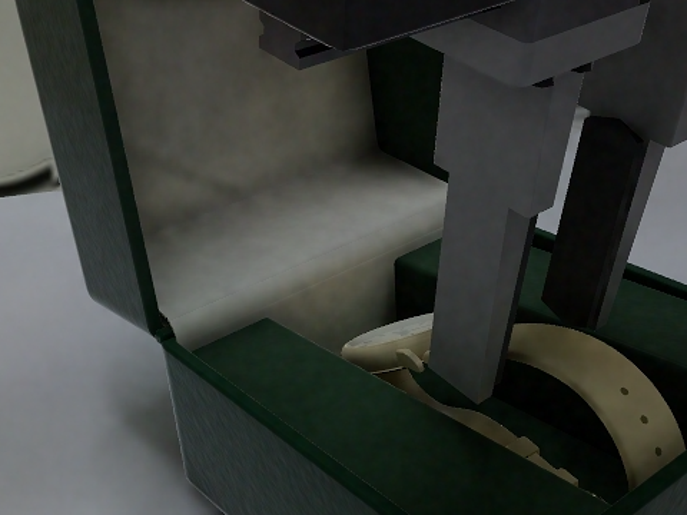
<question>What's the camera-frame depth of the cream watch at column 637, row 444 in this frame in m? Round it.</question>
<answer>Its depth is about 0.18 m.</answer>
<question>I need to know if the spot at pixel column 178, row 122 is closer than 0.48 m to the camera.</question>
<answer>yes</answer>
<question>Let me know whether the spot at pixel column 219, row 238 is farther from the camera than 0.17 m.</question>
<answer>yes</answer>
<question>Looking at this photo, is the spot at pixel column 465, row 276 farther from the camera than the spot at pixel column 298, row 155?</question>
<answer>no</answer>
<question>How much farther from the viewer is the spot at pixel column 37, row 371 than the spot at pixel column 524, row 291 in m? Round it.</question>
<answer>0.05 m.</answer>
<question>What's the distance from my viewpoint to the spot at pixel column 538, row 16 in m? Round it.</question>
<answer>About 0.12 m from the camera.</answer>
